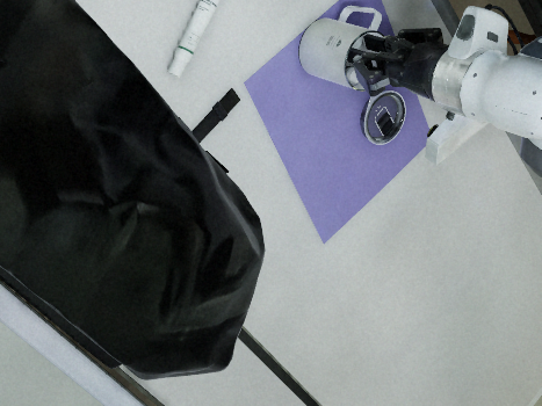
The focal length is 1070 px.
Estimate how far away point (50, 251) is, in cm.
95.8
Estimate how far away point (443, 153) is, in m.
1.363
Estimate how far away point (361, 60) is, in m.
1.410
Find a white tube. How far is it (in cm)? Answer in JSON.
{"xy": [194, 26], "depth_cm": 138.6}
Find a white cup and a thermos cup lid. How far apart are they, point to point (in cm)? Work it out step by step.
White cup: pixel (322, 51), depth ≈ 147.4 cm
Thermos cup lid: pixel (388, 123), depth ≈ 165.9 cm
Difference across the image ≈ 15.5 cm
Depth difference = 165.9 - 147.4 = 18.5 cm
Straight-line distance = √(difference across the image² + depth difference²) = √(15.5² + 18.5²) = 24.1 cm
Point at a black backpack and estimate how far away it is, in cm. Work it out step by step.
Location: (167, 285)
Edge pixels: (8, 285), (162, 96)
Size in pixels = √((162 - 8)² + (285 - 96)²) = 244 px
True size ≈ 23.3 cm
Depth = focal length · true size / size in pixels = 1070 · 23.3 / 244 = 102.2 cm
